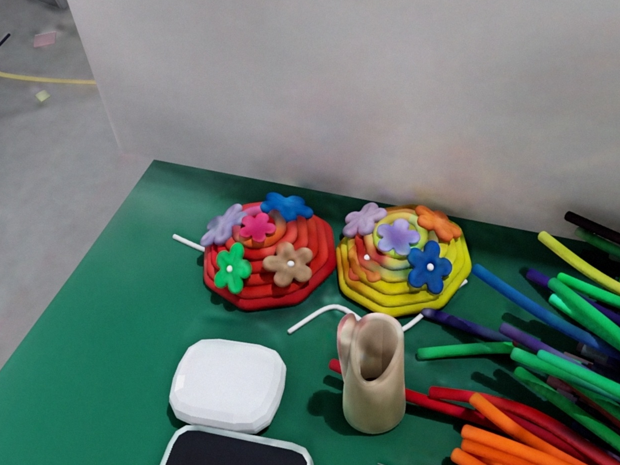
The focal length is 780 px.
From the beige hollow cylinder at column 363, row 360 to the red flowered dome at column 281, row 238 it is 0.10 m.
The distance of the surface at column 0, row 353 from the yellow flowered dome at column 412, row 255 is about 1.10 m.
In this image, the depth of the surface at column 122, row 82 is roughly 0.51 m.
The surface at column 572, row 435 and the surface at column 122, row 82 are 0.34 m apart.
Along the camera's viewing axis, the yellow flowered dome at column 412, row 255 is 0.44 m out.
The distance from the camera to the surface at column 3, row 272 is 1.47 m.
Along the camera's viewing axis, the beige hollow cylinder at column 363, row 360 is 0.39 m out.
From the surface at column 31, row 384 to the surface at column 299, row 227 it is 0.18 m.
